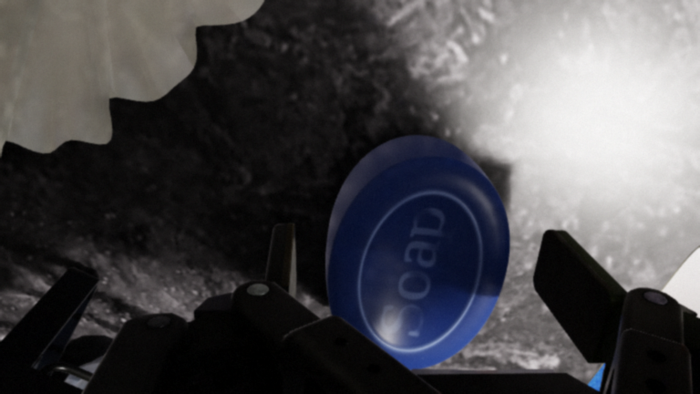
<question>Out of point (103,78) and point (447,160), which one is the farther away?</question>
<answer>point (447,160)</answer>
<question>Between point (103,78) and point (327,161), how far is it?</question>
<answer>7.6 centimetres</answer>
<question>Ranking point (47,270) and point (355,387) by distance from the camera, which comes out farther?</question>
<answer>point (47,270)</answer>
